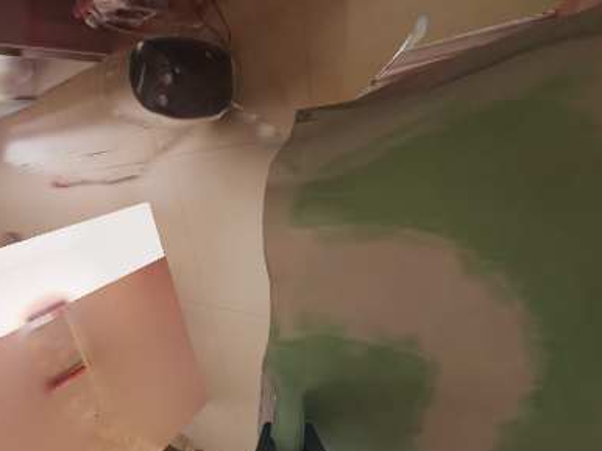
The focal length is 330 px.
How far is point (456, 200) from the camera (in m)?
0.075
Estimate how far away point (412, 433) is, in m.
0.104
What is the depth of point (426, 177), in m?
0.075
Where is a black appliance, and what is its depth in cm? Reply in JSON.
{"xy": [164, 75], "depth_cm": 98.2}
